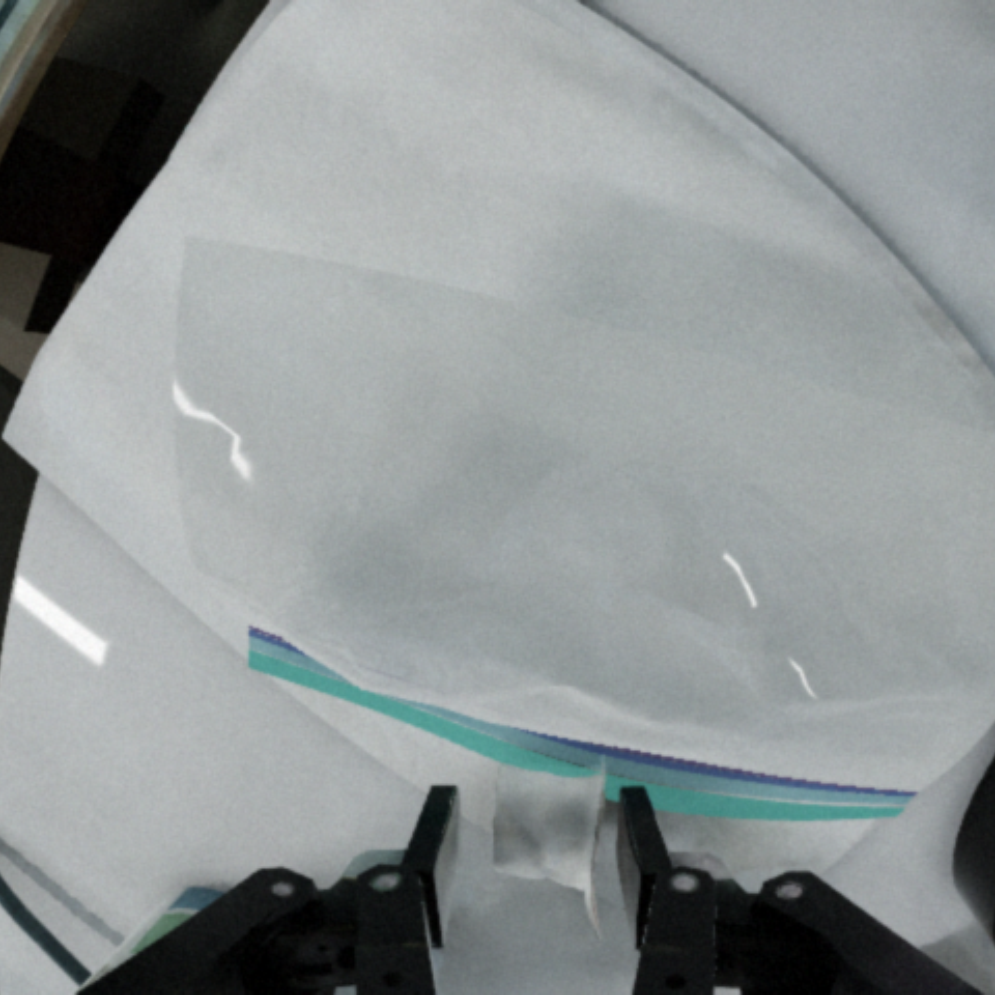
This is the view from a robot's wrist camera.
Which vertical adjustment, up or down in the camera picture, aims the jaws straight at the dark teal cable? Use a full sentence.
For the fingers to point right at the dark teal cable, the wrist-cam view says move down.
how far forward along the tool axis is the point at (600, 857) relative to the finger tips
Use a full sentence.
The axial distance from the jaws to the point at (600, 857) is 0.7 inches.
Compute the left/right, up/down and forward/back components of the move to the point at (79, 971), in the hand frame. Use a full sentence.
I can touch the point at (79, 971) with my fingertips by moving 7.2 inches to the left, 4.3 inches down and 0.3 inches forward.
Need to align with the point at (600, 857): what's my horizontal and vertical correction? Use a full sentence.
Lining the jaws up with the point at (600, 857) requires a translation of 0.7 inches to the right and 1.0 inches down.
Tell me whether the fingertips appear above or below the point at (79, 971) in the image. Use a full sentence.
In the image, the fingertips are above the point at (79, 971).
